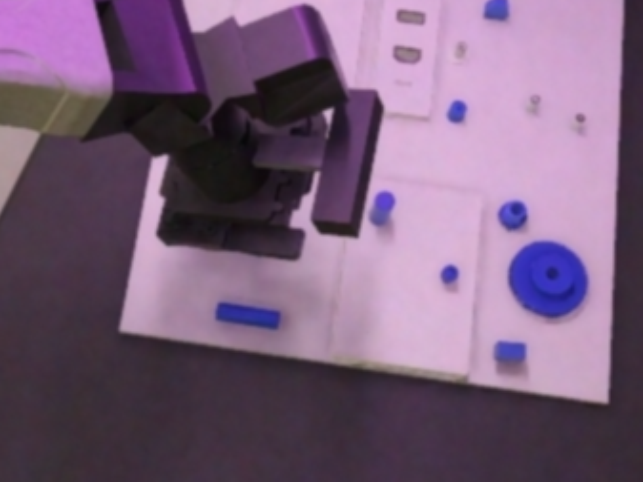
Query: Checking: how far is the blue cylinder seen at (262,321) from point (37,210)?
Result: 20.9cm
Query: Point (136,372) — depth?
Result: 84.4cm
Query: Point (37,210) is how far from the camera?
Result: 87.9cm
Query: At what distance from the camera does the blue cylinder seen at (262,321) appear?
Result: 84.3cm
